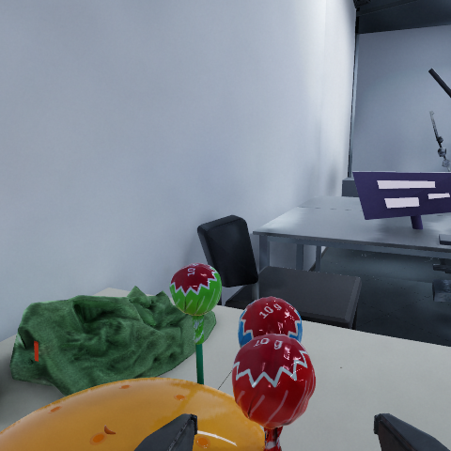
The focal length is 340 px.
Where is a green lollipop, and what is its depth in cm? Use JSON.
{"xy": [198, 278], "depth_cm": 17.2}
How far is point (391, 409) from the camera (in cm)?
45.3
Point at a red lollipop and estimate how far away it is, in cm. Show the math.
Pixel: (281, 367)
Endpoints: (233, 392), (313, 392)
Size in the image = 313 - 233 = 80 px
True size ≈ 2.5 cm
Depth = focal length × true size / size in the image = 340 × 2.5 / 80 = 10.6 cm
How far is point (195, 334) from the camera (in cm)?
18.7
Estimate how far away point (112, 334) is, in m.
0.528
